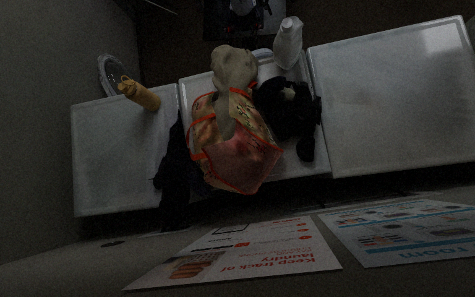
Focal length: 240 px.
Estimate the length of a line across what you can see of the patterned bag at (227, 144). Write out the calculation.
True size ≈ 33.7 cm
Edges: (191, 158), (268, 129)
Size in the image = √((268 − 191)² + (158 − 129)²) = 82 px
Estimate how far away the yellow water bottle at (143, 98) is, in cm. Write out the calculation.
True size ≈ 9.0 cm
Edges: (139, 105), (149, 90)
Size in the image = √((149 − 139)² + (105 − 90)²) = 18 px
Depth = focal length × true size / size in the image = 240 × 9.0 / 18 = 120.0 cm
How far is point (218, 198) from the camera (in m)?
2.347
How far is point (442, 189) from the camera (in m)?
1.080
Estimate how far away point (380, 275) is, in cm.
35.0
